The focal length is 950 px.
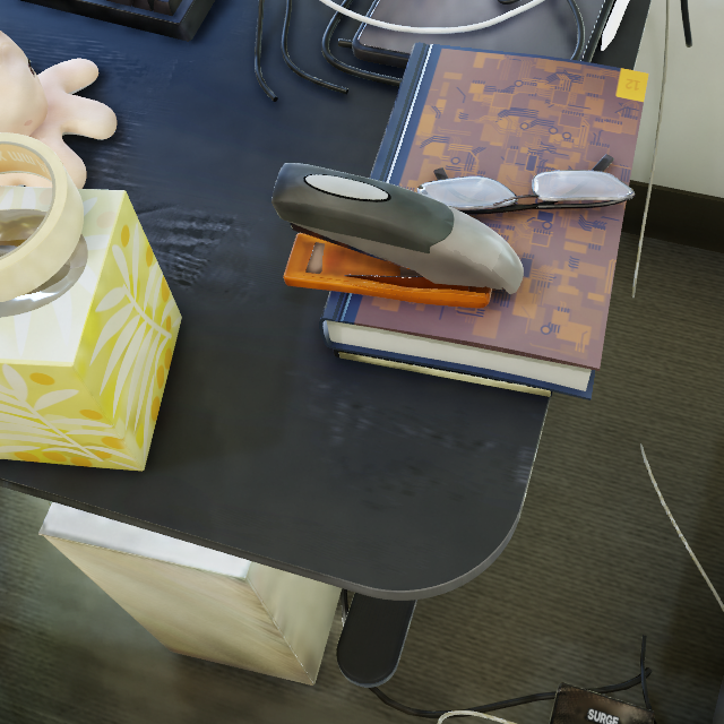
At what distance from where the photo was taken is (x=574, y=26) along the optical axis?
0.724m

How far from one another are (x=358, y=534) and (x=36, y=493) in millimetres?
203

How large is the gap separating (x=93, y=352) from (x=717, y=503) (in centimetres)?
104.9

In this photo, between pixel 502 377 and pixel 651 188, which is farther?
pixel 651 188

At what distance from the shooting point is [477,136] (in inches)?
24.62

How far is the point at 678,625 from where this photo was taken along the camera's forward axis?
123.1 cm

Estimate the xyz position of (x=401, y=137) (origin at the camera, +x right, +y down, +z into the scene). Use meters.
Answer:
(0.026, -0.149, 0.633)

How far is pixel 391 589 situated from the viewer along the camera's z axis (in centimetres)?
53.1

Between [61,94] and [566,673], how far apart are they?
0.917 meters

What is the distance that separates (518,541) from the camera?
130.4cm

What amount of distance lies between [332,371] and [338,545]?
0.115m

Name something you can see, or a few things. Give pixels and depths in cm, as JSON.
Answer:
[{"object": "glasses", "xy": [474, 198], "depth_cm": 57.5}, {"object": "notebook", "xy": [379, 360], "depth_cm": 59.6}, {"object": "beige tape roll", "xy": [17, 266], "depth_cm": 47.6}, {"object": "black cable", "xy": [324, 44], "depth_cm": 74.6}]

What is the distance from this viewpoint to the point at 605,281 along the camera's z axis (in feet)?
1.857

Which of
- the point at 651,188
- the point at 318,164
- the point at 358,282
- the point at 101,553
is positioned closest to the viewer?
the point at 358,282

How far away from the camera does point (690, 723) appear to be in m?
1.171

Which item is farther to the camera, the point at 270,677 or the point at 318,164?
the point at 270,677

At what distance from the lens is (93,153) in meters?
0.716

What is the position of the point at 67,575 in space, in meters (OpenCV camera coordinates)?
(-0.412, 0.298, 1.330)
